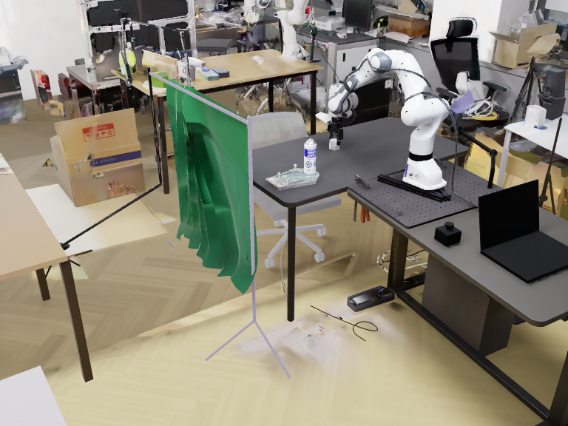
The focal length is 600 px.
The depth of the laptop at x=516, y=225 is 2.51 meters.
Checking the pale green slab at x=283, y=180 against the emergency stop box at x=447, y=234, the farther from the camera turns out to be the pale green slab.
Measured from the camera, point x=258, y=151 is 3.41 meters away.
